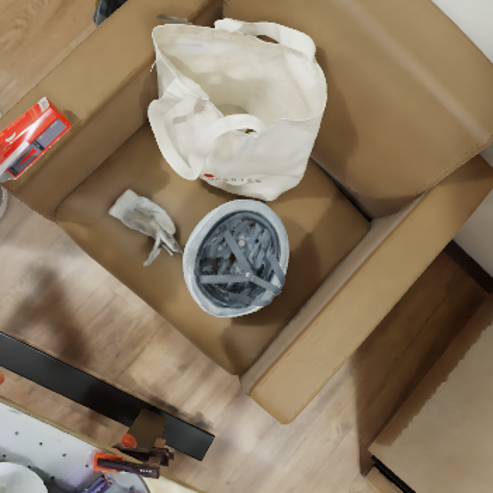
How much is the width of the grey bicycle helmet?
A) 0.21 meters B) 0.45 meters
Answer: A
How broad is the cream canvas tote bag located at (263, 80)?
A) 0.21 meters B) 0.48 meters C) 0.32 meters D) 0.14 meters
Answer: C
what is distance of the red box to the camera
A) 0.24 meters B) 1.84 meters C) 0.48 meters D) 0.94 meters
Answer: D
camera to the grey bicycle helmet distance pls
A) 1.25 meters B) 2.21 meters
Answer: A
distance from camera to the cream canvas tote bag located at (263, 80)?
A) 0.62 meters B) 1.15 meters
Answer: B
